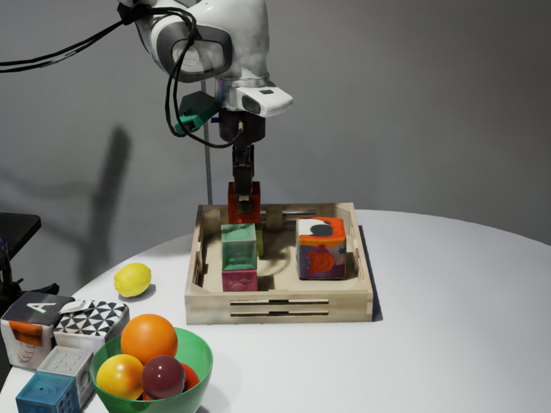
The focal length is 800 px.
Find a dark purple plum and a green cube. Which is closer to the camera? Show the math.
Dark purple plum: at (164, 369), depth ≈ 93.0 cm
Green cube: at (244, 253), depth ≈ 122.6 cm
Compare the depths: 93.0 < 122.6
Closer: dark purple plum
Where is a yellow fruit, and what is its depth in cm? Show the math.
Position in the image: (131, 285)
Edge pixels: (118, 292), (147, 266)
Size in pixels = √((147 - 118)² + (292 - 266)²) = 39 px
Real size ≈ 5.9 cm
Depth = focal length · real size / size in pixels = 800 · 5.9 / 39 = 121.0 cm
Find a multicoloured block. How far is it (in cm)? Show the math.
Position in the image: (326, 258)
Edge pixels: (321, 217), (321, 278)
Size in pixels = 278 - 217 = 61 px
Real size ≈ 10.2 cm
Depth = focal length · real size / size in pixels = 800 · 10.2 / 61 = 133.8 cm
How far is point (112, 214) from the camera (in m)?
2.235
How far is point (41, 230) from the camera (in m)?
2.299
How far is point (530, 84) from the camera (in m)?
1.884
